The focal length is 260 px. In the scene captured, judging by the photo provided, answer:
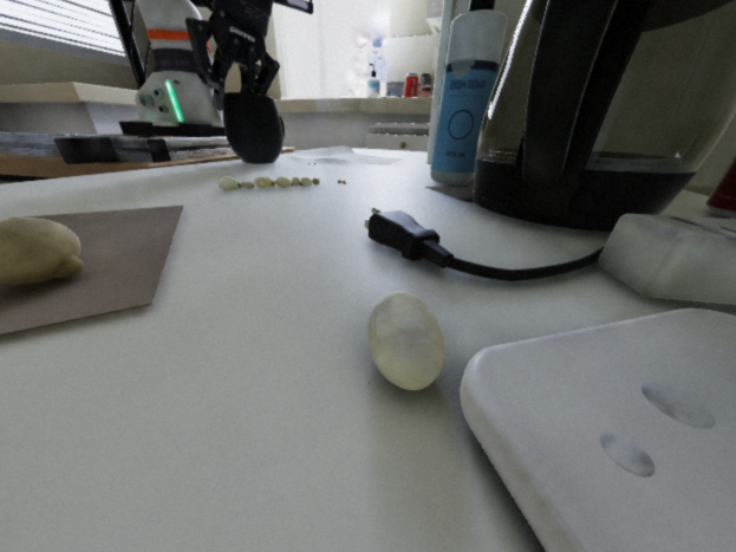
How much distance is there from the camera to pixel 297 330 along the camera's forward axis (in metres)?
0.094

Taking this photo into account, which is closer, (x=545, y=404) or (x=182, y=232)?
(x=545, y=404)

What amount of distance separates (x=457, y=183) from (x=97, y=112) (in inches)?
65.68

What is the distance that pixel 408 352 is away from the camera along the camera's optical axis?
0.212 ft

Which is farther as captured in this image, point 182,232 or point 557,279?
point 182,232

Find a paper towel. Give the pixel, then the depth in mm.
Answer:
(346,151), 703 mm

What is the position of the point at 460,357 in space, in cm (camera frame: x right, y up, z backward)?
(3.0, -2.7, -8.5)

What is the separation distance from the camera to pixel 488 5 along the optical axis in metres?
0.290

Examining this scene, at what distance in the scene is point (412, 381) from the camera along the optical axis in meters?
0.063

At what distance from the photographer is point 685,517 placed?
4.1cm

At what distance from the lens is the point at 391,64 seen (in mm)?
1682

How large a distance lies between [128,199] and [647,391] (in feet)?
1.193

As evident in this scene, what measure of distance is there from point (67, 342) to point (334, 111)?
159.7cm

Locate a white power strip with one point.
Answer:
(642, 246)

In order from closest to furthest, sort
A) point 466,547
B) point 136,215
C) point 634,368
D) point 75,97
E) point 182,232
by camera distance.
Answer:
point 466,547
point 634,368
point 182,232
point 136,215
point 75,97

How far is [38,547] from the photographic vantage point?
0.142ft

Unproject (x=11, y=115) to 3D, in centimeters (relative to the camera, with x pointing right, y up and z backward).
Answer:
(-186.5, 83.6, -135.4)

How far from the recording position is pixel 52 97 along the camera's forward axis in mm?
1135

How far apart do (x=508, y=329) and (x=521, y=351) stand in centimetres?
3.0
